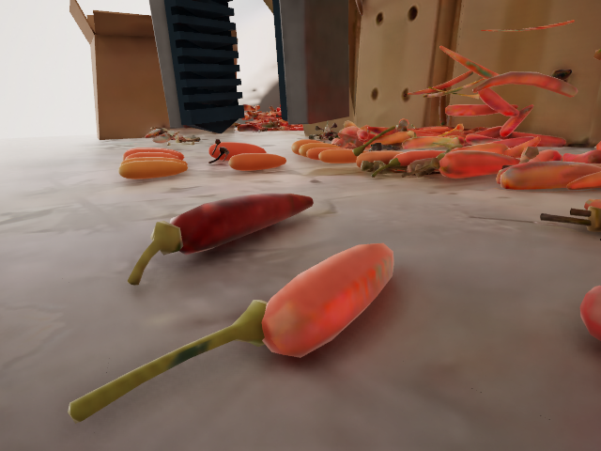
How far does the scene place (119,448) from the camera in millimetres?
49

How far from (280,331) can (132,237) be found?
92mm

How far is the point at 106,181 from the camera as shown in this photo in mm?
269

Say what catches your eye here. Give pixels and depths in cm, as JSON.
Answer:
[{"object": "red chili", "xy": [206, 235], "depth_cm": 11.1}]

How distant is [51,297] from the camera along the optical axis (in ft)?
0.306

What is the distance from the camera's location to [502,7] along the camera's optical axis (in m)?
0.426

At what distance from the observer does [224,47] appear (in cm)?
13.4

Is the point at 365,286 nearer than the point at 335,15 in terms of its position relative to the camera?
Yes

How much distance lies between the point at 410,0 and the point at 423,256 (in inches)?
18.93

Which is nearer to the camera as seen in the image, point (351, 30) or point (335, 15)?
point (335, 15)

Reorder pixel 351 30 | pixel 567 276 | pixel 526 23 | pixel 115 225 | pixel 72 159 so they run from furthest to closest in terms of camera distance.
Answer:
pixel 351 30 > pixel 72 159 > pixel 526 23 > pixel 115 225 > pixel 567 276

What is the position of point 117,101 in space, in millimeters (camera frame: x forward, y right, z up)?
(862, -355, 242)

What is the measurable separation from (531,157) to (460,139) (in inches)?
7.36

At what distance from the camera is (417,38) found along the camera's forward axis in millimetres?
507

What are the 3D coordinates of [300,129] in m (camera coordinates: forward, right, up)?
(1.048, 0.001, 0.227)

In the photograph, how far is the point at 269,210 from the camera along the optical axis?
137mm

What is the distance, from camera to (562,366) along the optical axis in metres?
0.063

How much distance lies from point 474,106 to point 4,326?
373 mm
